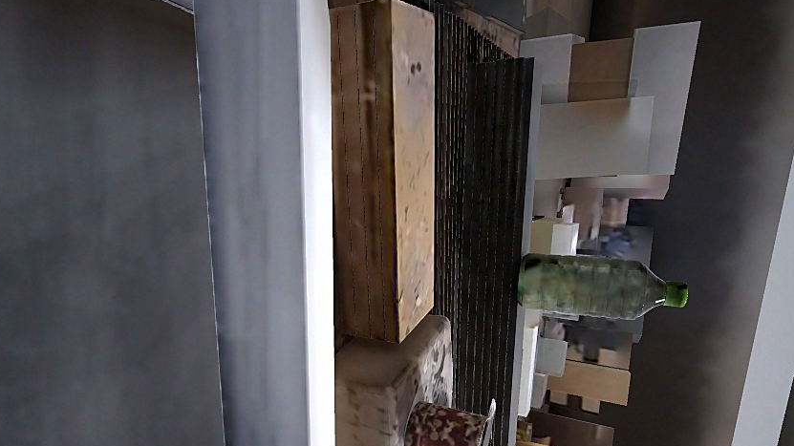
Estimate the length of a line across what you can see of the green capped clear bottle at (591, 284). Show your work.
Real span ≈ 7.8 cm
Endpoints: (589, 316), (594, 258)
Apparent span = √((594 - 589)² + (316 - 258)²) = 58 px
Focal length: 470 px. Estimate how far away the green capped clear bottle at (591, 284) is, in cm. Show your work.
Depth = focal length · real span / apparent span = 470 · 7.8 / 58 = 63.2 cm
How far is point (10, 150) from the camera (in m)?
0.106
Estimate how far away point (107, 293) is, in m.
0.131
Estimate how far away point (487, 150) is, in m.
0.640
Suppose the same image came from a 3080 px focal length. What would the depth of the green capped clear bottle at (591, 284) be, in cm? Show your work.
Depth = focal length · real span / apparent span = 3080 · 7.8 / 58 = 414.2 cm
